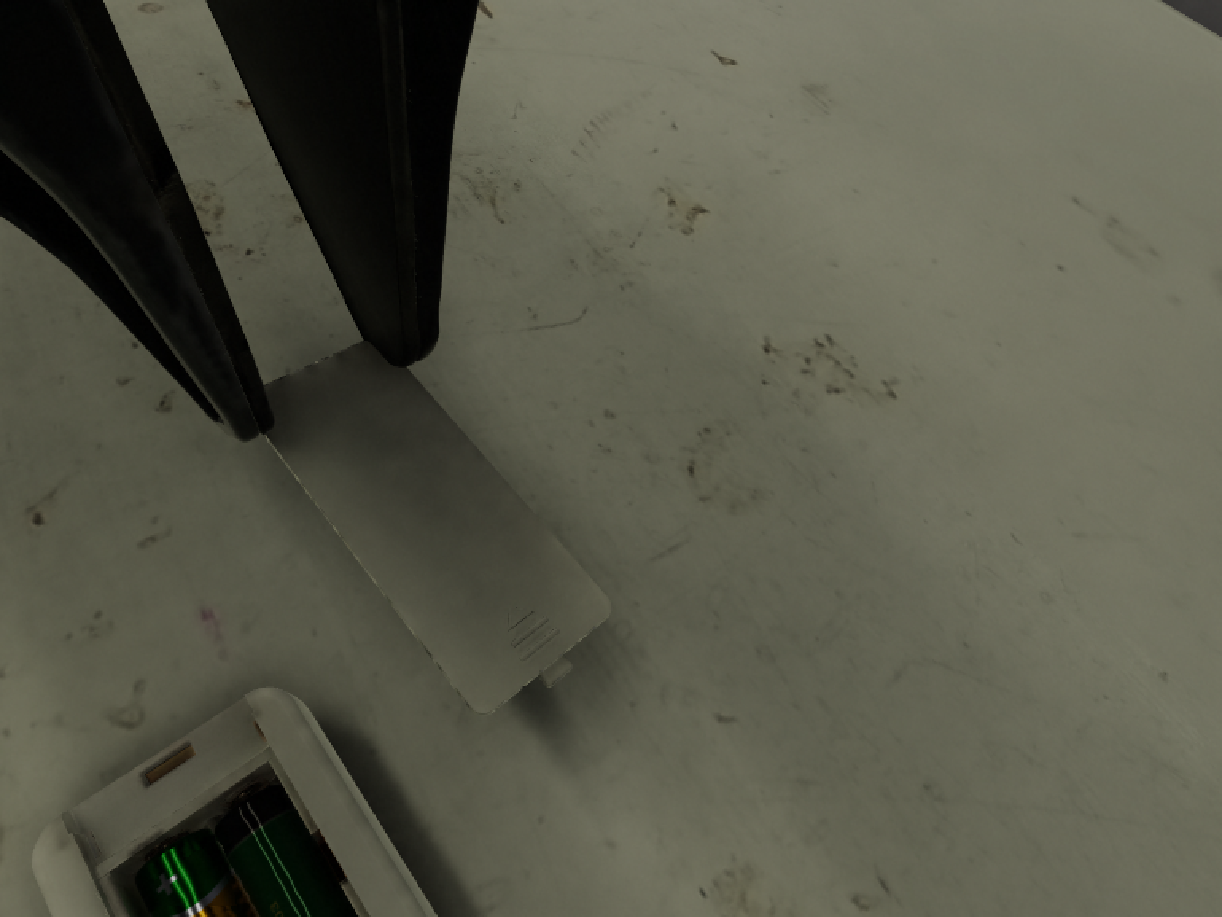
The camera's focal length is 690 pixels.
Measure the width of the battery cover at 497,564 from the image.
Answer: 2.4 centimeters.
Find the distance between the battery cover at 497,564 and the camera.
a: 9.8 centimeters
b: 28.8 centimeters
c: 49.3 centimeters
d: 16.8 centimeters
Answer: a
